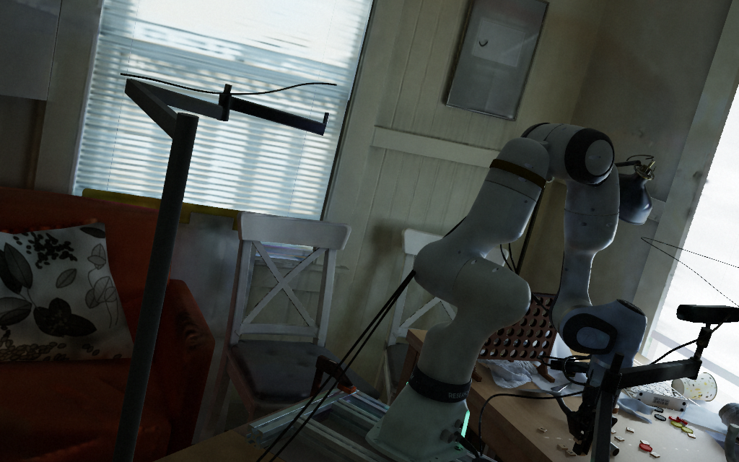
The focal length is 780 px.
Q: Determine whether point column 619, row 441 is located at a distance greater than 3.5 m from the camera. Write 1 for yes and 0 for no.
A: 0
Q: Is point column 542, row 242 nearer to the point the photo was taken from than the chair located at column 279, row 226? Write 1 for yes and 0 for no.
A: 0
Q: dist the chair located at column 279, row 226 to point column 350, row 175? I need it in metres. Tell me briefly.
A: It's about 0.37 m.
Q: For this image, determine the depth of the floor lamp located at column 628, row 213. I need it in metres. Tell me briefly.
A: Its depth is about 2.49 m.
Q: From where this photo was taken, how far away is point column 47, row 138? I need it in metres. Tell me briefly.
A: Around 2.42 m.
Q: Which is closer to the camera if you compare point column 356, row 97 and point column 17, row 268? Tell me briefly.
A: Point column 17, row 268 is in front.
